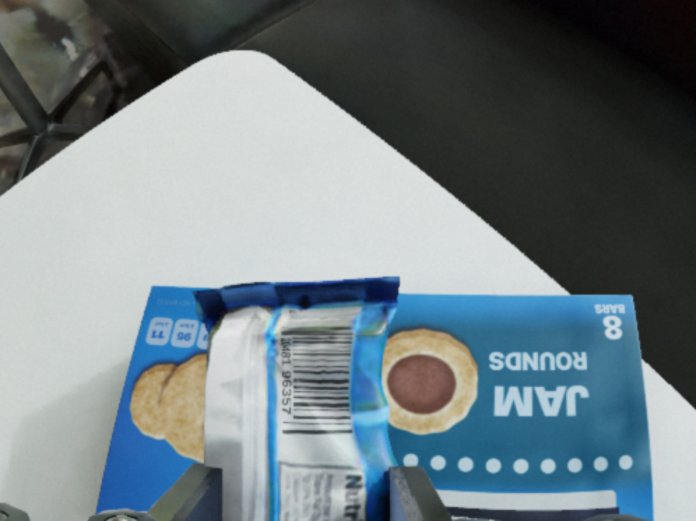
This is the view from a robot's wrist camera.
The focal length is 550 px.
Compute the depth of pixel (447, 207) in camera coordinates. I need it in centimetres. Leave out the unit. 27.5
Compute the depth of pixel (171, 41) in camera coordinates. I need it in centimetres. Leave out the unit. 84.5
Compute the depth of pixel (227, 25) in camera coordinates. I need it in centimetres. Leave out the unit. 83.1
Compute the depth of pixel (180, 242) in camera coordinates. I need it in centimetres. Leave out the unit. 28.4
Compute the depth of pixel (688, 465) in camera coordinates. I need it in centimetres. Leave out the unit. 19.2
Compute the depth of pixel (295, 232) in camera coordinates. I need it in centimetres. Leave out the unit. 27.8
